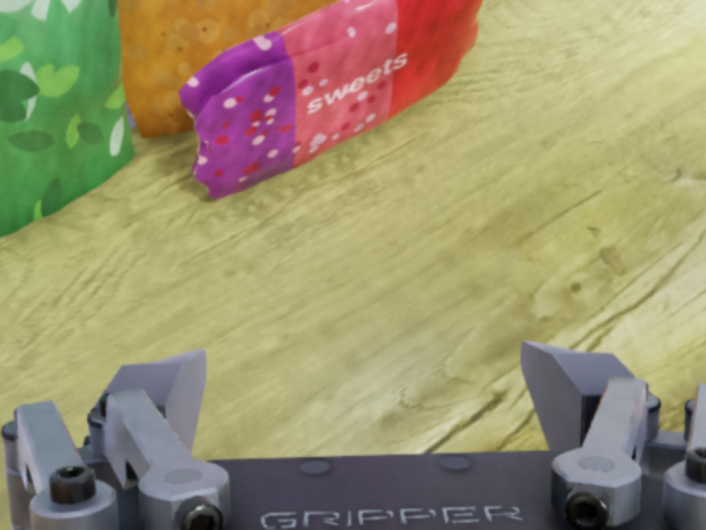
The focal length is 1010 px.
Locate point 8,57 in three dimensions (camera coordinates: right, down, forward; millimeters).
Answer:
(-132, -80, 390)

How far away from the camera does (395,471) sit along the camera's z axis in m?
0.141

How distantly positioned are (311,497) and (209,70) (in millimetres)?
307

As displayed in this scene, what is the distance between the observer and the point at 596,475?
0.124 meters

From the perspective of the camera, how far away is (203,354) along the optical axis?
0.229 meters

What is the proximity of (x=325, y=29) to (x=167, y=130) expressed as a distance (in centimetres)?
11.4

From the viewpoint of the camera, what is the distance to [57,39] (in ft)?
1.298

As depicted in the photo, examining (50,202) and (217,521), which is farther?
(50,202)

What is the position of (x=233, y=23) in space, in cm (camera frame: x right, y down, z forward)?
(-5.4, -10.9, 45.5)

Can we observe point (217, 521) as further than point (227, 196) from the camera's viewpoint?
No

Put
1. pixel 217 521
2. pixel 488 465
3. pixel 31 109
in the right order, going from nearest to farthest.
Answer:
1. pixel 217 521
2. pixel 488 465
3. pixel 31 109

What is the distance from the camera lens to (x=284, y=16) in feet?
1.511

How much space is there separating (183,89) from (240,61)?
2.6cm

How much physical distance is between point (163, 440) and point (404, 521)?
35mm

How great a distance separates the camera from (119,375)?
0.192 m

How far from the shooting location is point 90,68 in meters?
0.419

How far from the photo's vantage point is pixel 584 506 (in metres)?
0.122
